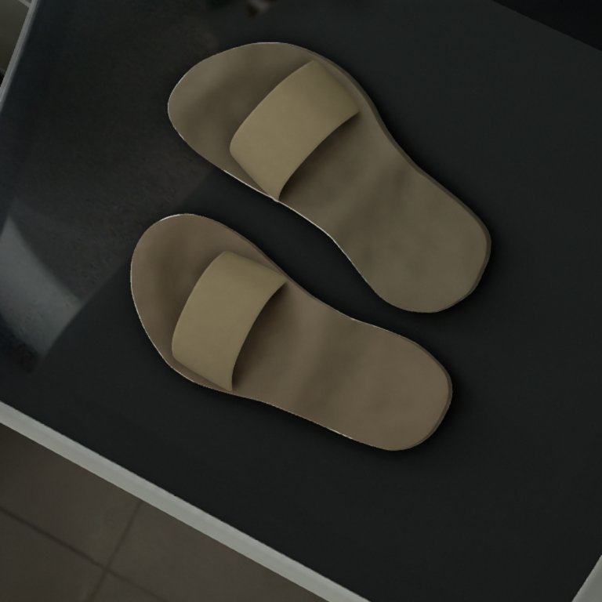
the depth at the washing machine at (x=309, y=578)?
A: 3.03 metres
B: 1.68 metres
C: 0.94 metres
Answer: B: 1.68 metres
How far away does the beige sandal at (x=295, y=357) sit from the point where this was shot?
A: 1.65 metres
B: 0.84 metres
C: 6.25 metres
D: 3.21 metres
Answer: A: 1.65 metres
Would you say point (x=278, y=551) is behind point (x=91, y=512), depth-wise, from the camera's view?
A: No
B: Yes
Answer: A: No
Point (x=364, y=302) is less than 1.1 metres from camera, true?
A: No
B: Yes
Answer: A: No
